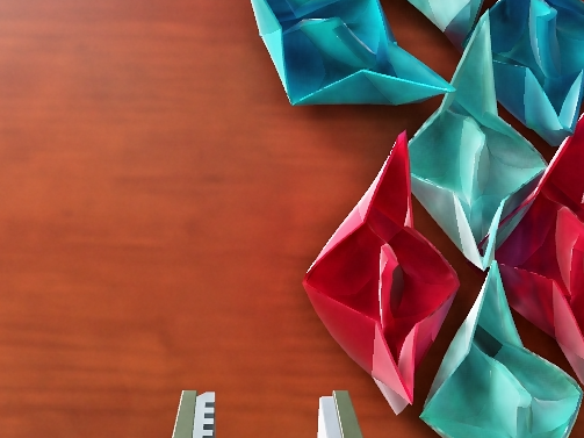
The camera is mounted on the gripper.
You point straight at the pale aqua paper boat at pixel (x=460, y=136) after moving 6 centimetres to the right and 5 centimetres up.
I can touch the blue paper boat at pixel (x=340, y=63) with my fingertips by moving 3 centimetres to the right, 7 centimetres up and 10 centimetres forward.
The side of the gripper that the red paper boat at pixel (x=377, y=264) is on is the right.
